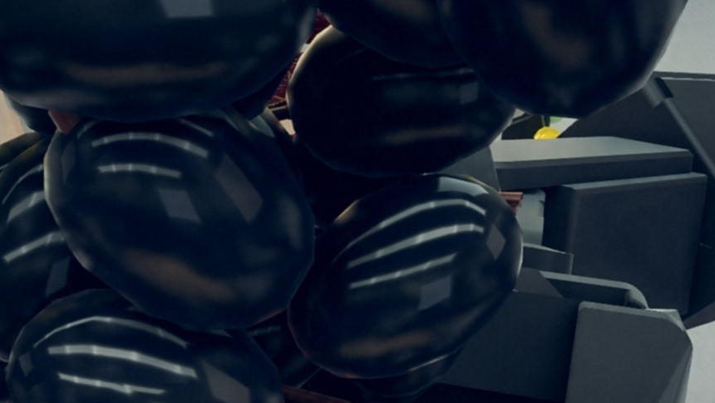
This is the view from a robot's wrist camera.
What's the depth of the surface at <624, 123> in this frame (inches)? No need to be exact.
18 inches or so.
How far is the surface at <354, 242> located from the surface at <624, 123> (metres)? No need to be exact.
Somewhere around 0.38 metres.
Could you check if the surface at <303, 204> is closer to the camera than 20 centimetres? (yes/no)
Yes
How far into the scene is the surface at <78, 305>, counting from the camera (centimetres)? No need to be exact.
9 centimetres from the camera.
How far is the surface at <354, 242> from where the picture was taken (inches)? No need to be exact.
Roughly 4 inches.
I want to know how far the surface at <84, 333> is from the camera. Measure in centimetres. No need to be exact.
It's 8 centimetres away.
